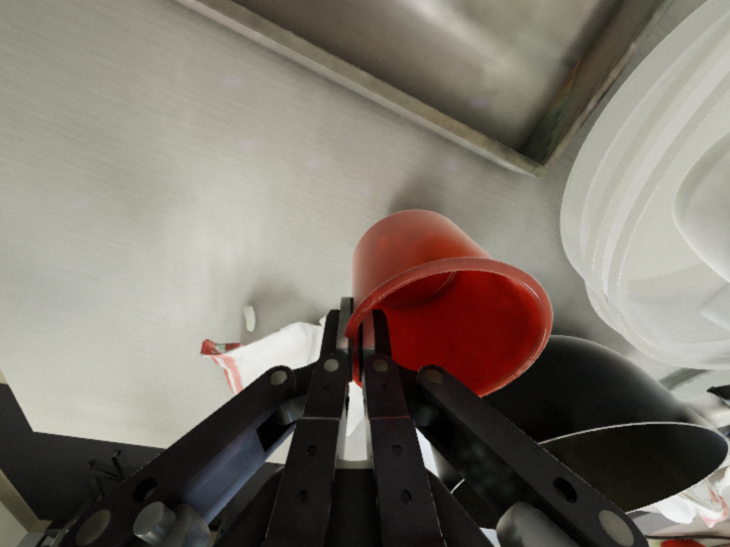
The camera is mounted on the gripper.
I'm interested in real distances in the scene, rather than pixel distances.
Report the point-to-point distance between the spot at pixel (654, 474) and the spot at pixel (171, 99). Tell me briefly.
Looks like 22.0 inches.
Report the point-to-point distance between the spot at pixel (630, 13) and the clear plastic container at (629, 138). Tell me briefly.
Looks like 2.4 inches.
Report the point-to-point distance between the spot at pixel (530, 73) and the spot at pixel (477, 228). Tell me briefly.
Looks like 3.9 inches.
Report the point-to-point distance between the spot at pixel (506, 451) and the spot at pixel (701, 405). Tell me briefly.
Looks like 10.8 inches.
